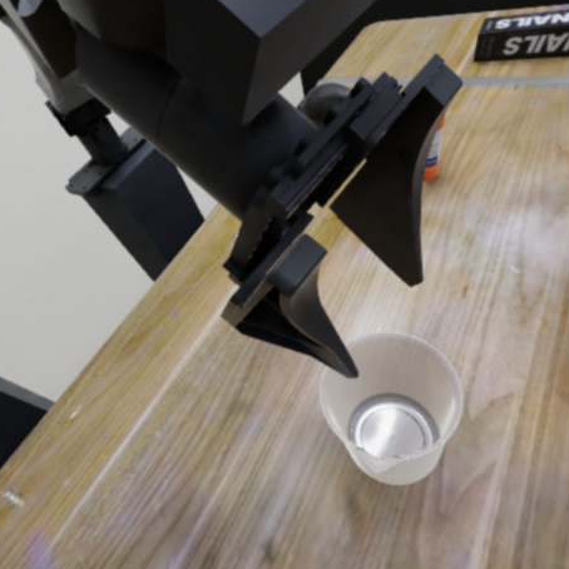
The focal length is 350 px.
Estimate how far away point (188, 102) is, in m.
0.15
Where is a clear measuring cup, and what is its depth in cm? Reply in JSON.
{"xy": [382, 404], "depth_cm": 28.6}
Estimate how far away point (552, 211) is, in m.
0.35
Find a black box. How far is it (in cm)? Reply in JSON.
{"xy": [535, 34], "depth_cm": 46.9}
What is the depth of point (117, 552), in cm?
28.1
